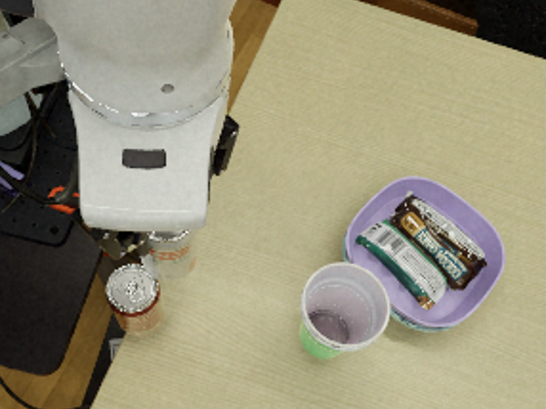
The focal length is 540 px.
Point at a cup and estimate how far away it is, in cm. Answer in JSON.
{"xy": [350, 314], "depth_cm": 64.9}
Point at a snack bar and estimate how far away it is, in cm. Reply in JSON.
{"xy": [430, 241], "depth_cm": 67.5}
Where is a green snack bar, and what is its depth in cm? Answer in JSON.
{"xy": [390, 255], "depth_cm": 67.8}
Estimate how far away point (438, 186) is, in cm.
72.2
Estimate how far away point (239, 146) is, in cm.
78.3
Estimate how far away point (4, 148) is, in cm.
66.1
